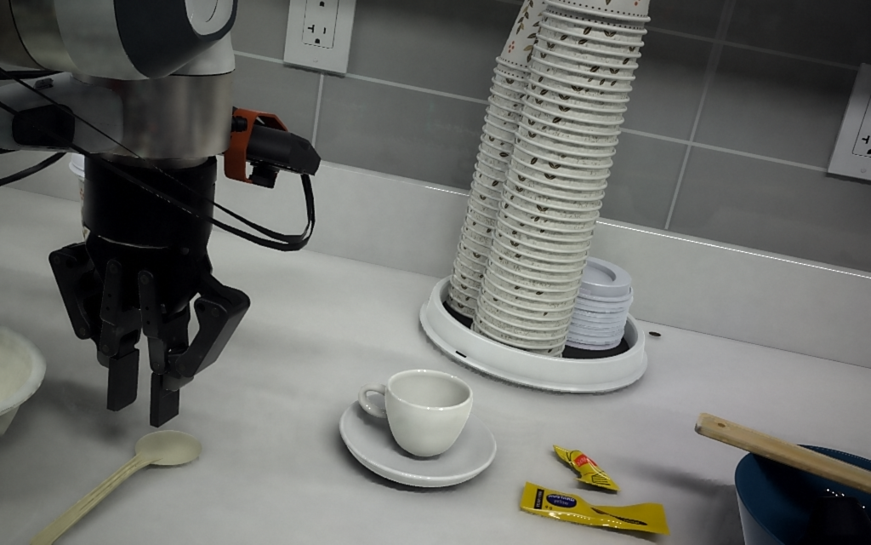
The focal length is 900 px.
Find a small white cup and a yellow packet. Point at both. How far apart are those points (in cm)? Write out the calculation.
Small white cup: pixel (417, 423), depth ≈ 63.2 cm
Yellow packet: pixel (555, 509), depth ≈ 63.5 cm
Offset in the image plane ≈ 11.5 cm
Depth offset = 63.5 − 63.2 = 0.3 cm
Distance = √(offset in the image plane² + depth offset²) = √(11.5² + 0.3²) = 11.5 cm
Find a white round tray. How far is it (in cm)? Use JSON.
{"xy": [489, 352], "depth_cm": 81.4}
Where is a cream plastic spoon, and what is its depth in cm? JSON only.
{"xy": [164, 444], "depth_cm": 61.6}
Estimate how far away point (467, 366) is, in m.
0.829
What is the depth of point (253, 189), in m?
1.019
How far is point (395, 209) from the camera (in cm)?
100.7
